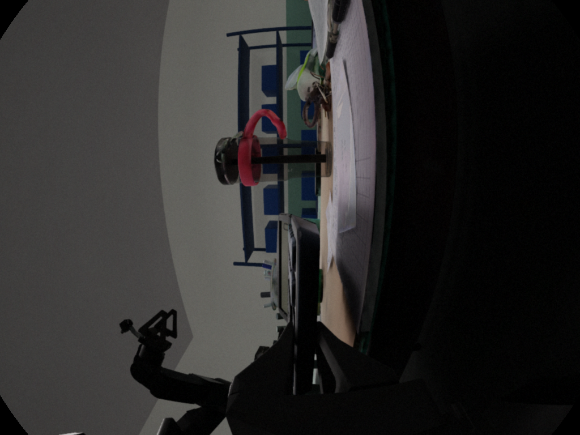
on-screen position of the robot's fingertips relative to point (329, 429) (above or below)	above
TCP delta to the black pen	3.0 centimetres to the right, 22.7 centimetres up, 3.3 centimetres forward
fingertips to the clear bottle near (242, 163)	29.9 centimetres
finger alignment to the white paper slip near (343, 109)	3.9 centimetres to the right, 15.3 centimetres up
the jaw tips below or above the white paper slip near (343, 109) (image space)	below
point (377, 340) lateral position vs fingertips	5.7 centimetres to the right
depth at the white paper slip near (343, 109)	19.3 centimetres
